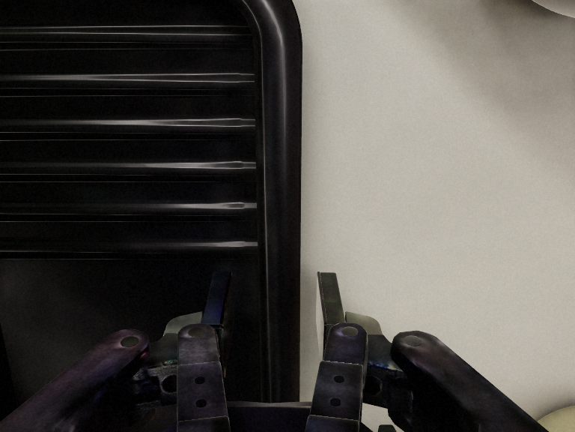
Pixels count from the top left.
[request] Pixel (528, 147) is further than pixel (352, 406) by how much? Tell me briefly.
[reply] Just about 9.6 cm.
[request] Pixel (135, 28) is further than pixel (427, 354) by how much? Tell me briefly.
[reply] Just about 5.1 cm.
[request] Pixel (511, 286) is further than pixel (337, 302) by how much? Tell me briefly.
[reply] Just about 6.0 cm.
[request] What's the distance from my viewpoint to pixel (511, 425)? Tell me briefly.
[reply] 13.3 cm.
